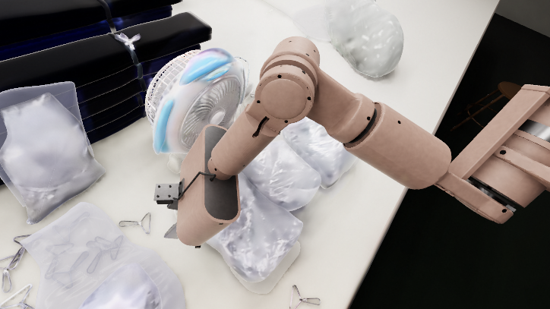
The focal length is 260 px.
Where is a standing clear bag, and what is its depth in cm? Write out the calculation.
Location: (28, 121)
Endpoints: (7, 90), (78, 194)
Apparent size = sqrt((78 - 7)^2 + (194 - 90)^2) = 126 px
Physical size: about 23.8 cm
Distance from the camera = focal length * physical size / apparent size = 260 * 23.8 / 126 = 49.1 cm
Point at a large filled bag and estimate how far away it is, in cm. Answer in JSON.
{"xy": [371, 41], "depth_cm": 108.7}
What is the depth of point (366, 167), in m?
0.796
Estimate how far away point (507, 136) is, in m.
0.282
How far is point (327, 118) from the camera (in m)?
0.298
